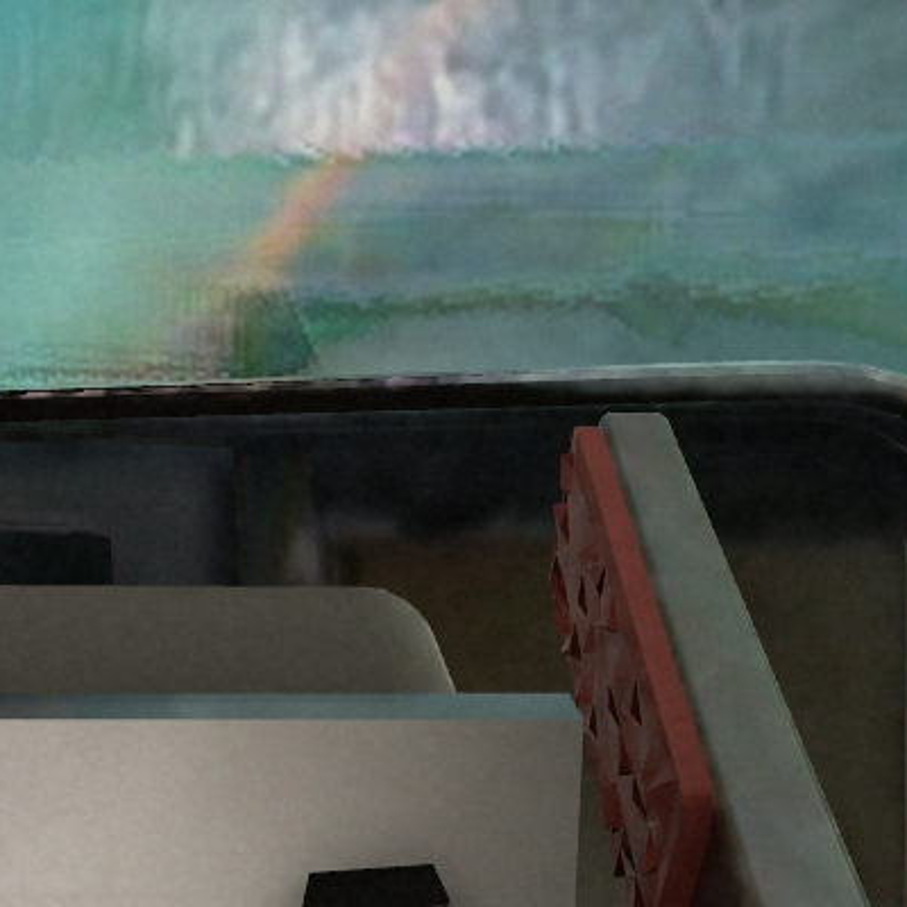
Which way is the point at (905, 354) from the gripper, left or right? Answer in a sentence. To grasp the point at (905, 354), the jaws have to slide right.
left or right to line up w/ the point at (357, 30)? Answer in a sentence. To bring the tool in line with the point at (357, 30), nudge it right.
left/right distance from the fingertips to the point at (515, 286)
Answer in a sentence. Seen from the wrist camera, the point at (515, 286) is offset from the fingertips by 49 mm to the right.
